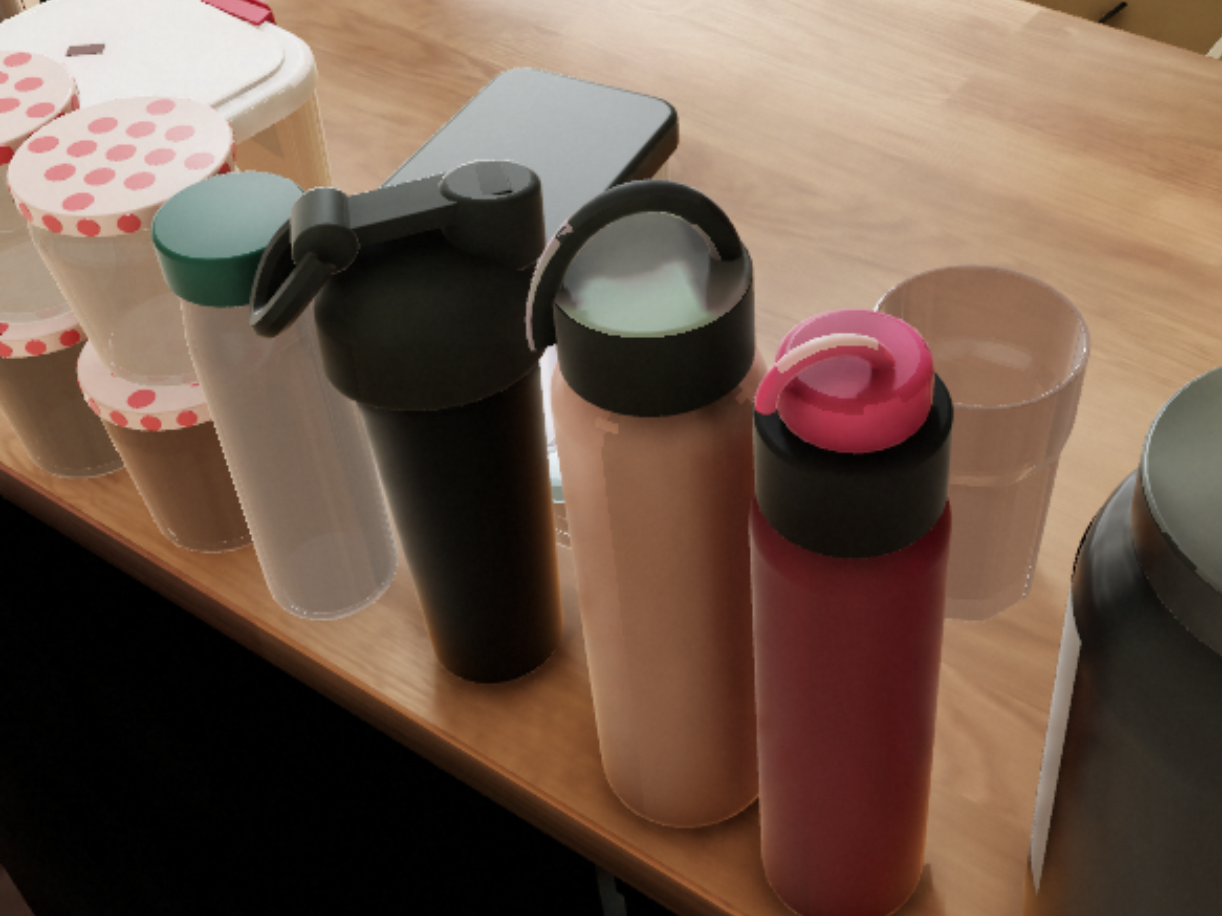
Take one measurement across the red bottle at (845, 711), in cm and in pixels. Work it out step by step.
Actual size: about 5.7 cm
Endpoints: (757, 711), (936, 711)
Size in pixels = 936 - 757 = 179 px
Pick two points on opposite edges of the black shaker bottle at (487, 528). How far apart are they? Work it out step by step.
Actual size: about 5.6 cm
Endpoints: (402, 549), (552, 514)
Size in pixels = sqrt((552 - 402)^2 + (549 - 514)^2) = 154 px
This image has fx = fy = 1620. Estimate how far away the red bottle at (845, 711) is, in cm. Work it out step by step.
Depth = focal length * actual size / size in pixels = 1620 * 5.7 / 179 = 51.6 cm
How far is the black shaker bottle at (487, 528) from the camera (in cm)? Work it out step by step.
Depth = focal length * actual size / size in pixels = 1620 * 5.6 / 154 = 58.9 cm
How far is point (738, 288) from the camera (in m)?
0.46
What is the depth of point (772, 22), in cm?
104.5
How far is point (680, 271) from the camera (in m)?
0.47
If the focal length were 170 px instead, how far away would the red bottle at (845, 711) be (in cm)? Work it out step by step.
Depth = focal length * actual size / size in pixels = 170 * 5.7 / 179 = 5.4 cm
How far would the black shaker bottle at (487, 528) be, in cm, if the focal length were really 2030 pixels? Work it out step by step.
Depth = focal length * actual size / size in pixels = 2030 * 5.6 / 154 = 73.8 cm
